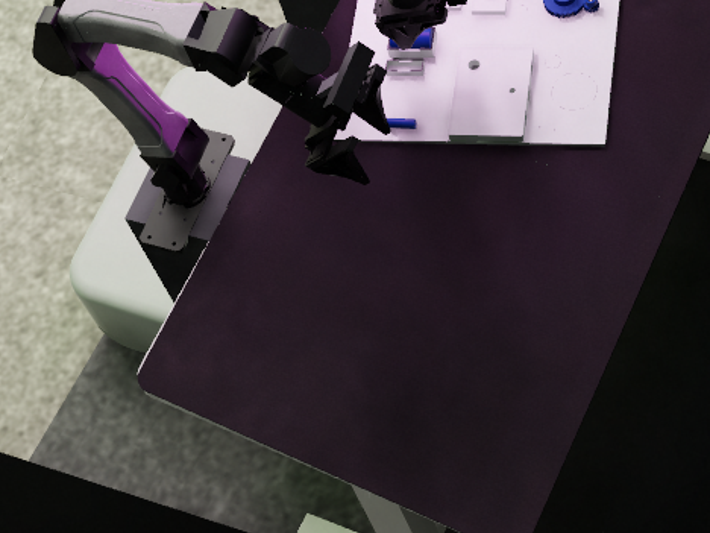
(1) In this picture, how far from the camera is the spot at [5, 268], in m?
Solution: 3.58 m, roughly.
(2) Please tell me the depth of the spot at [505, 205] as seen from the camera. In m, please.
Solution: I'd say 2.56 m.
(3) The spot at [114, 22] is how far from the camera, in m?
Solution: It's about 2.28 m away.
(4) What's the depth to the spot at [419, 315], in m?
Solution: Depth: 2.50 m.
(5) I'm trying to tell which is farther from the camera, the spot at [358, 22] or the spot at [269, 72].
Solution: It's the spot at [358, 22].
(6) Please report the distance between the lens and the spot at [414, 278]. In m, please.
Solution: 2.53 m.
